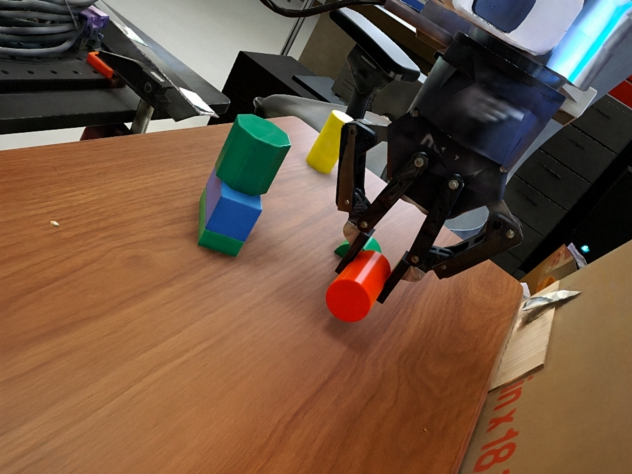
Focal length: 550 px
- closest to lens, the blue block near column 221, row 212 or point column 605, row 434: point column 605, row 434
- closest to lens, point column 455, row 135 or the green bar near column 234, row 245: point column 455, row 135
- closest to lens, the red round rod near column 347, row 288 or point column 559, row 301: the red round rod near column 347, row 288
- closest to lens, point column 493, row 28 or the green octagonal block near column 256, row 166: point column 493, row 28
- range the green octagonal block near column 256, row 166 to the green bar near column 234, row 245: 58 mm
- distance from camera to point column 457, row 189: 339 mm
